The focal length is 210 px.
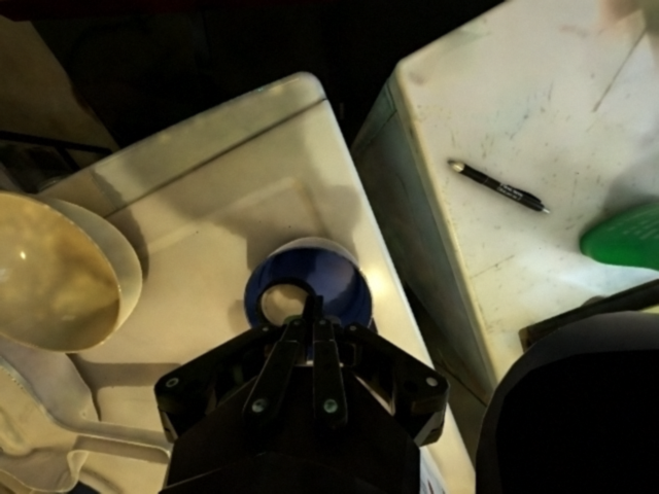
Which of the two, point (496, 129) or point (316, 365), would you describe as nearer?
point (316, 365)

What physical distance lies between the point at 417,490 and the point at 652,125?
0.45 meters

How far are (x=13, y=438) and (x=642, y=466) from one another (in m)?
0.59

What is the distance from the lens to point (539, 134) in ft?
0.82

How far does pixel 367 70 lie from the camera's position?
3.353ft

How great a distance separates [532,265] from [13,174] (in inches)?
62.44

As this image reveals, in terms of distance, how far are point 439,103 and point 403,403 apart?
0.29 metres

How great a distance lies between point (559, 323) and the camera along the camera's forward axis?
1.056 ft

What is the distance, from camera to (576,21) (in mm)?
218

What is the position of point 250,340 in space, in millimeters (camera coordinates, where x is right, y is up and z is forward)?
(-43, -51, 117)

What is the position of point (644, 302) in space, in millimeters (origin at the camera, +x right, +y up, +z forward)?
(458, -80, 309)

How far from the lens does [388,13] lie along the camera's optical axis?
95.9cm

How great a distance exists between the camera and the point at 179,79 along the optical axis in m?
1.05

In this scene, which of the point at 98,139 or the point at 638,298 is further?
the point at 98,139

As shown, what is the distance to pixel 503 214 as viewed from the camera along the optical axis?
0.28 meters

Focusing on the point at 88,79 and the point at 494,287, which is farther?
the point at 88,79

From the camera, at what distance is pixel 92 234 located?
16.0cm
